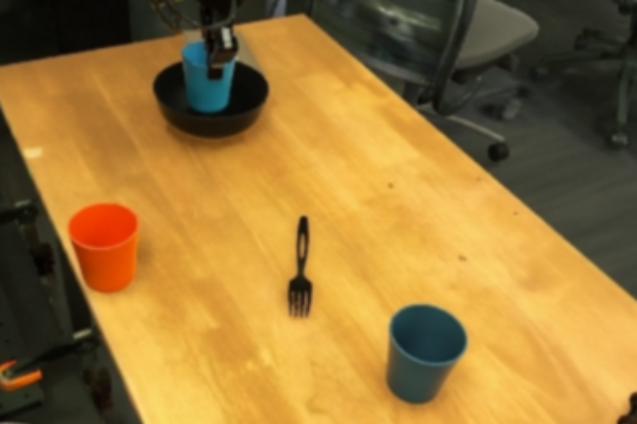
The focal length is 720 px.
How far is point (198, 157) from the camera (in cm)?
104.1
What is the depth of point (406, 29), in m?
1.765
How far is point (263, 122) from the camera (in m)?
1.121
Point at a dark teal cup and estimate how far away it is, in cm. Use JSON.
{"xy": [411, 369], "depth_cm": 69.8}
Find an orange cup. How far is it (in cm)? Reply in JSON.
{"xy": [115, 253], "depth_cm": 77.8}
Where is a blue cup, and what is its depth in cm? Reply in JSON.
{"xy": [212, 100], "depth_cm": 103.7}
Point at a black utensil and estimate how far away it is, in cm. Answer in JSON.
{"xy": [301, 280], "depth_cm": 85.2}
